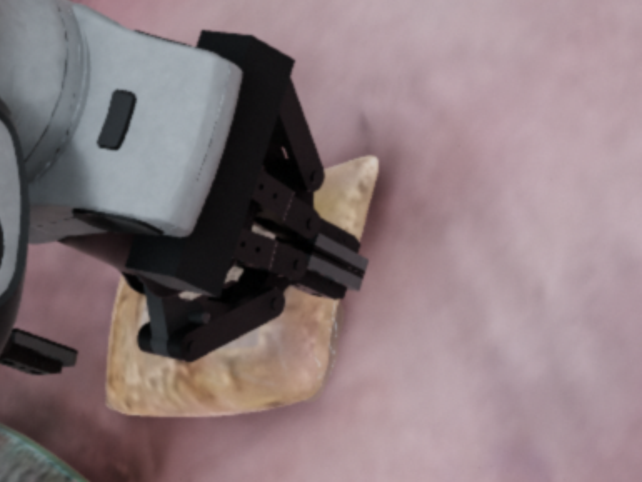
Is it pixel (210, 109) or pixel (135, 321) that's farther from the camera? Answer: Pixel (135, 321).
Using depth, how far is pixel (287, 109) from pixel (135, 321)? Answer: 17.6 cm.
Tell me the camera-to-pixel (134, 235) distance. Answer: 102.1 cm.
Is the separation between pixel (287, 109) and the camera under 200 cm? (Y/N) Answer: Y.
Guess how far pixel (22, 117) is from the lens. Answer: 95.1 cm.
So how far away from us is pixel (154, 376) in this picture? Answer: 122.2 cm.
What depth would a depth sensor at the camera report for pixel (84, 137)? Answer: 96.3 cm.
